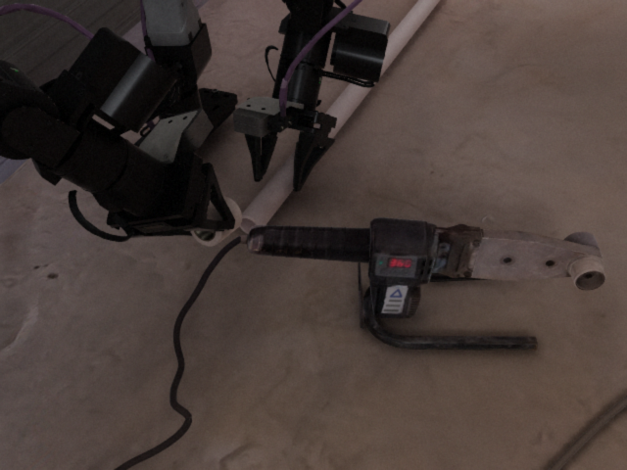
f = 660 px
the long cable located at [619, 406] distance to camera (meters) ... 0.602
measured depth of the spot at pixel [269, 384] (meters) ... 0.657
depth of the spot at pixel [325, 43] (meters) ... 0.812
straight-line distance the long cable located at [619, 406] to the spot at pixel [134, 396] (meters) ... 0.459
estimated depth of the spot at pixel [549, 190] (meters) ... 0.841
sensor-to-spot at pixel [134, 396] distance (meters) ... 0.659
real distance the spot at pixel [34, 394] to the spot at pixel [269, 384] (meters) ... 0.239
